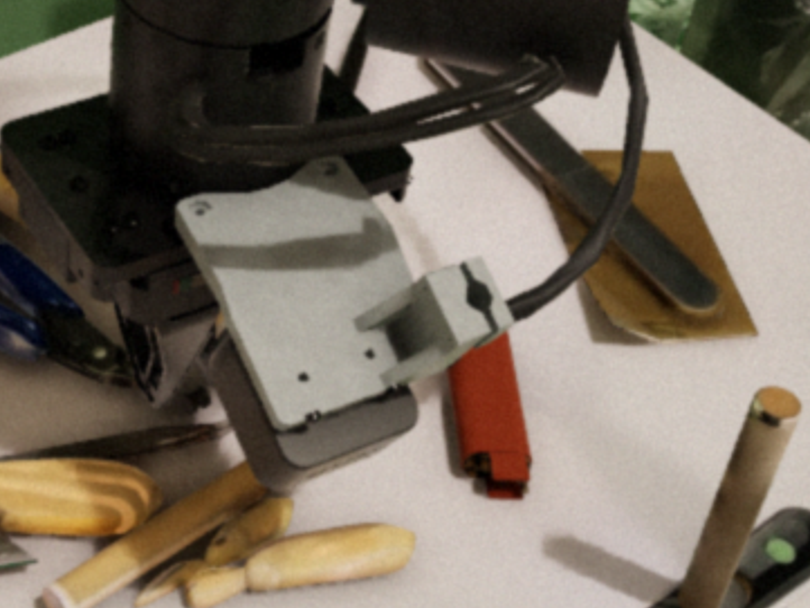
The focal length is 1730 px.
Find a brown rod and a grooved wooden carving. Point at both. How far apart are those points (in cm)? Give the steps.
Brown rod: at (725, 510), depth ~ 46.9 cm
Grooved wooden carving: at (34, 496), depth ~ 50.9 cm
Gap in the image plane ~ 19.2 cm
Depth gap = 50.9 - 46.9 = 4.0 cm
Total distance = sqrt(gap in the image plane**2 + depth gap**2) = sqrt(19.2**2 + 4.0**2) = 19.6 cm
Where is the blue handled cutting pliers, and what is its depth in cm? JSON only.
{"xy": [59, 321], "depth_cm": 57.4}
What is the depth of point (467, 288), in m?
0.434
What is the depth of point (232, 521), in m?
0.514
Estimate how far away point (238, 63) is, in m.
0.430
